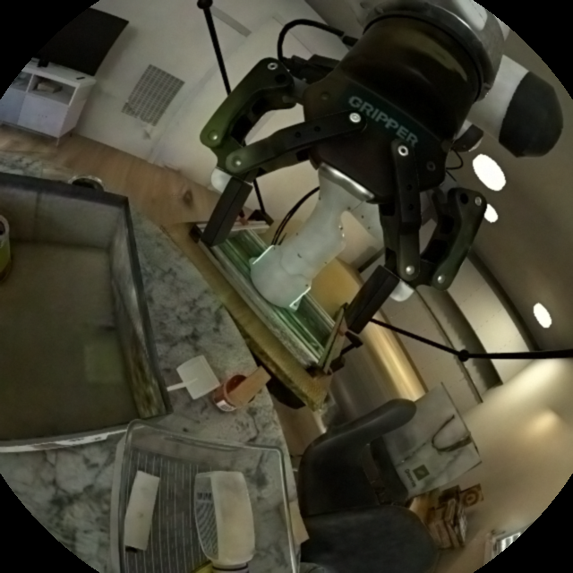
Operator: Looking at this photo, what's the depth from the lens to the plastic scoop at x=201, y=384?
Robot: about 0.278 meters
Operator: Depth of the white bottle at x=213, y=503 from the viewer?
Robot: about 0.158 meters
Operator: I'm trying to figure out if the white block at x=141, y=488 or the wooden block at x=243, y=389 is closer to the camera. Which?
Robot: the white block
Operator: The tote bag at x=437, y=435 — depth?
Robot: about 0.834 meters
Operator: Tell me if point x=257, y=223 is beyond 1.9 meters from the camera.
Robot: nope
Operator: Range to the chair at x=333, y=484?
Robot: about 0.651 meters
